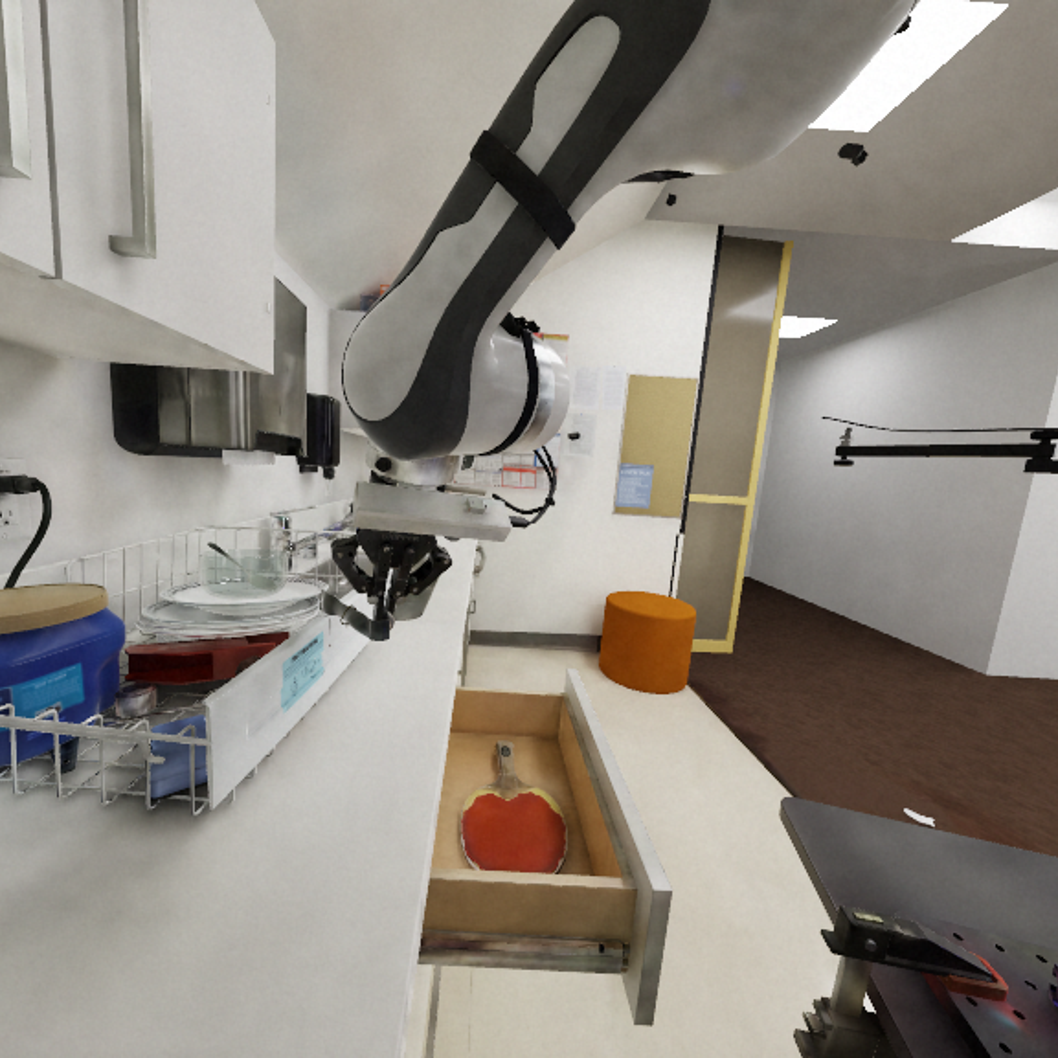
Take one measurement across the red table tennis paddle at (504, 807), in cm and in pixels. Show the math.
Physical size ≈ 14.6 cm
Edges: (462, 807), (560, 807)
Size in the image = 560 - 462 = 98 px
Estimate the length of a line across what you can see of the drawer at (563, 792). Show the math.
Physical size ≈ 41.5 cm
Edges: (538, 969), (580, 676)
Size in the image = √((580 - 538)² + (969 - 676)²) = 296 px
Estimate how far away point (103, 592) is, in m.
0.53
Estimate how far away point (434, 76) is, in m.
1.01
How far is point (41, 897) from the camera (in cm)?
32.7
